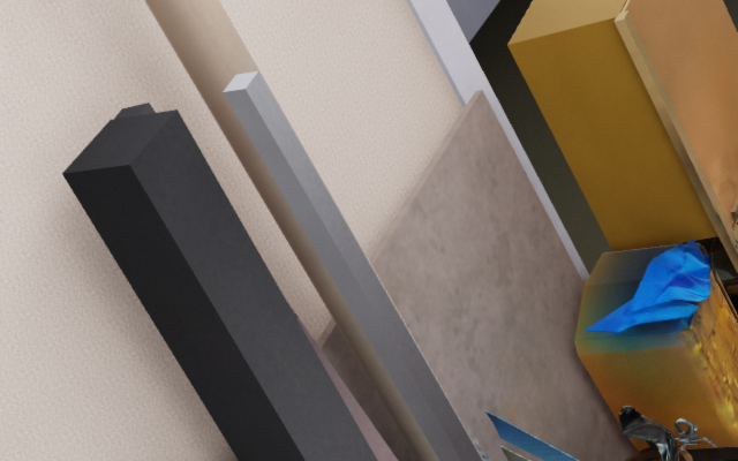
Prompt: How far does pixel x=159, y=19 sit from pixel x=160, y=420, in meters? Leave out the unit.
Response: 0.65

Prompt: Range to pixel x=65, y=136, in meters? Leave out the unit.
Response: 3.16

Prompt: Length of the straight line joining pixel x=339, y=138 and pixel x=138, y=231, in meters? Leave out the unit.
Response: 0.77

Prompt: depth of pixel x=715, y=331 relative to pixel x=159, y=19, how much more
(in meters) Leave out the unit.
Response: 0.91

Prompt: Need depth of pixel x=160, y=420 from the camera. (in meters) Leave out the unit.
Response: 3.26

